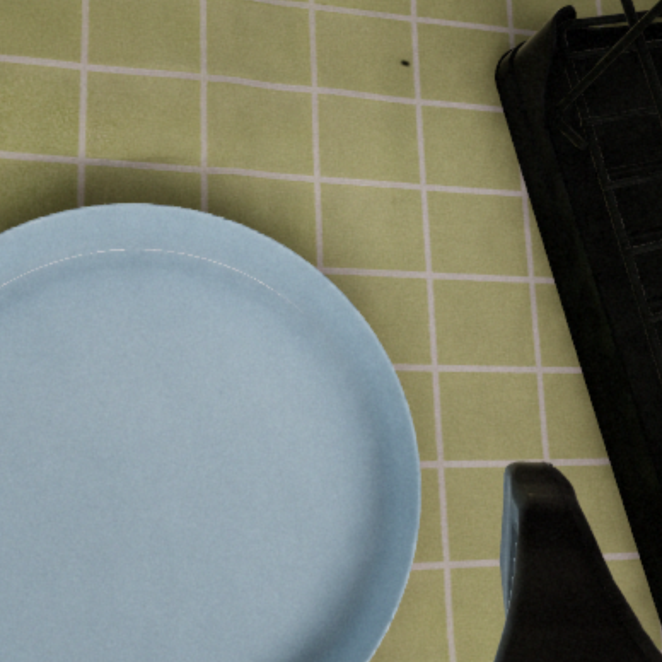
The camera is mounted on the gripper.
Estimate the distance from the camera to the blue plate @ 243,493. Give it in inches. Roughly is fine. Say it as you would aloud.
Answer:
Eleven inches
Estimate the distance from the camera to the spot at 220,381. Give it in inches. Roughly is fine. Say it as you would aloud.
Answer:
Eleven inches
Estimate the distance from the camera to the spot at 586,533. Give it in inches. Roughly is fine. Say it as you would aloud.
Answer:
Four inches
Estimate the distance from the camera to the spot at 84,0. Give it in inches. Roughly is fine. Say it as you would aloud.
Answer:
Thirteen inches
